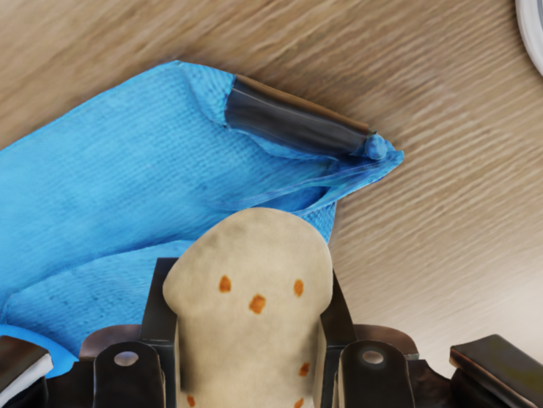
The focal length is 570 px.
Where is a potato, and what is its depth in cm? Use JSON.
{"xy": [252, 389], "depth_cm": 11.8}
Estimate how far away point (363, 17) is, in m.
0.188
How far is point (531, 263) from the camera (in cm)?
22.8
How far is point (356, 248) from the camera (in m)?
0.225
